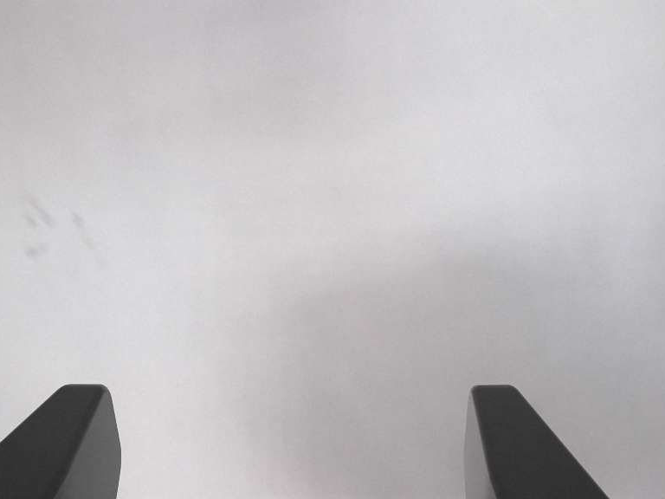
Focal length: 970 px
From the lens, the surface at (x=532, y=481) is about 74mm away.
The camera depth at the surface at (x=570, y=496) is 72mm.
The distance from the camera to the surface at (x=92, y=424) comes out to 84mm.
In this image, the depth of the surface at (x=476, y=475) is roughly 83mm.
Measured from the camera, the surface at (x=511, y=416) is 83mm away.
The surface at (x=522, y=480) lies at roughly 74mm from the camera.
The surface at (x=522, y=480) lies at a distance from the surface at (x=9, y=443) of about 42mm.
